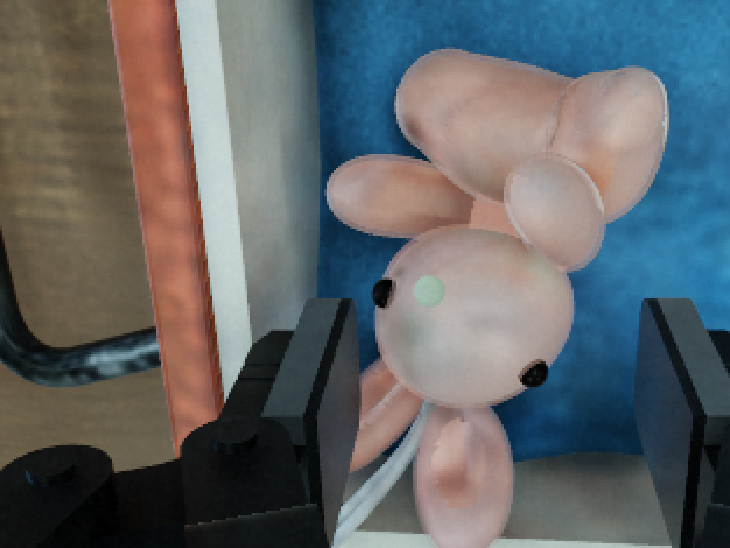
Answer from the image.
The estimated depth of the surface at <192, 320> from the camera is 6 inches.
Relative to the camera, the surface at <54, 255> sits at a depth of 10 inches.
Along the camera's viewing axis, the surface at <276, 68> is 7 inches out.
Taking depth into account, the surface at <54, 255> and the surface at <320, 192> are 4 inches apart.
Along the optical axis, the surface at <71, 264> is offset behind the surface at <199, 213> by 4 inches.
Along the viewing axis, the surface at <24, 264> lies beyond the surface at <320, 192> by 3 inches.
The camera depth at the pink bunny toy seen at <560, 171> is 6 inches.
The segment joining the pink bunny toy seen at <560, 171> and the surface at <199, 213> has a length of 2 inches.
